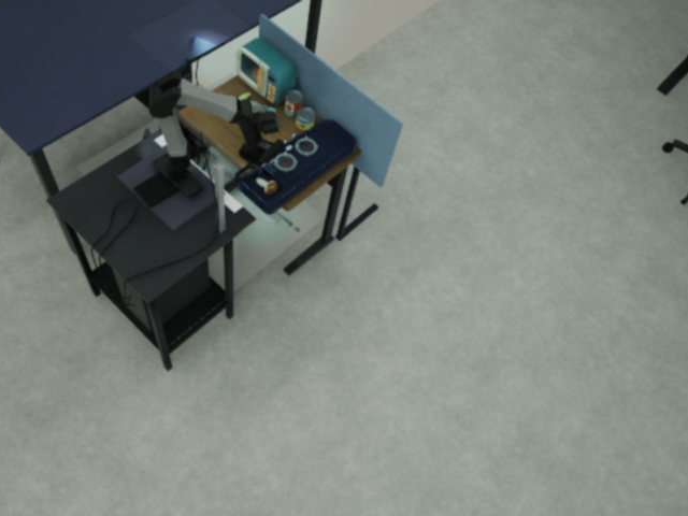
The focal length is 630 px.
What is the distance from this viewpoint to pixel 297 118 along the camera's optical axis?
2.39 m

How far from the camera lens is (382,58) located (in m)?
3.68

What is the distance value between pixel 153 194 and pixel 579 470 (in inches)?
79.14

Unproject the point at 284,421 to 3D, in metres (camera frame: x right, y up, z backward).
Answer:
(-0.240, -0.658, -2.527)

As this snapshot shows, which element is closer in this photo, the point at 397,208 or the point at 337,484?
the point at 337,484

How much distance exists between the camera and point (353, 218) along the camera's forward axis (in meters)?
3.08

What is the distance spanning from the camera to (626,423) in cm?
274.4

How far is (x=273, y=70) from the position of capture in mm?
2338

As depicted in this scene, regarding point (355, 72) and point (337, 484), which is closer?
point (337, 484)

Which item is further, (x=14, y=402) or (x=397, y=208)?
(x=397, y=208)

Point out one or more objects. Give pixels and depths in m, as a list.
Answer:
- dark blue toy stove (305, 152): 2.296 m

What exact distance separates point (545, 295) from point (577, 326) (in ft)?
0.66

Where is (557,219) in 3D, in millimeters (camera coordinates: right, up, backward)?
(1096, 196, -3257)

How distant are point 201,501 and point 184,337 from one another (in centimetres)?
61.7

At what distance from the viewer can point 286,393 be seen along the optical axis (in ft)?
8.48

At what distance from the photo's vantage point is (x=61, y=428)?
2389 millimetres

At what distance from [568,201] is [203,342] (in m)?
2.00

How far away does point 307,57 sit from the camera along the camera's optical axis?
7.562 ft
